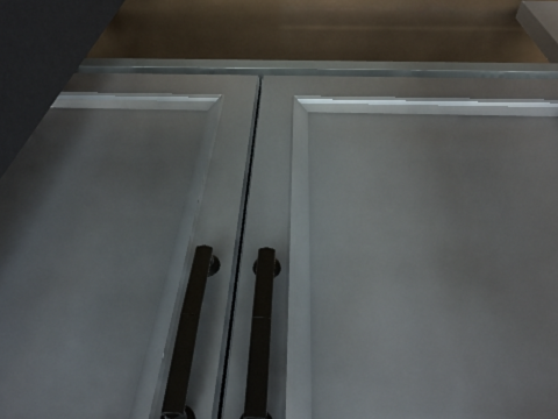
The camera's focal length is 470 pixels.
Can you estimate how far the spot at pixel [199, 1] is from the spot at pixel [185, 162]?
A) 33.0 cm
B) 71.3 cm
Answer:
A
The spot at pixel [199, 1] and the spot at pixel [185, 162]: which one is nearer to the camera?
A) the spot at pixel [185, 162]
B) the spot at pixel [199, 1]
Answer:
A
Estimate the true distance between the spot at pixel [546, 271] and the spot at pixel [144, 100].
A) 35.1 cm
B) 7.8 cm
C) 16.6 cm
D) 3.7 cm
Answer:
A
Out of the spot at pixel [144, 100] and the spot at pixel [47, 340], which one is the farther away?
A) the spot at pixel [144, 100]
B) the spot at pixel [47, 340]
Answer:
A
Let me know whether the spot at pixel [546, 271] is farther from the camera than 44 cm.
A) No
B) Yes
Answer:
A
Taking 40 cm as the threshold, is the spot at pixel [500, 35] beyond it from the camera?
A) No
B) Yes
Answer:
B
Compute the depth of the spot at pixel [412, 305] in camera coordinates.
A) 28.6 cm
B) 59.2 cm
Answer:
A
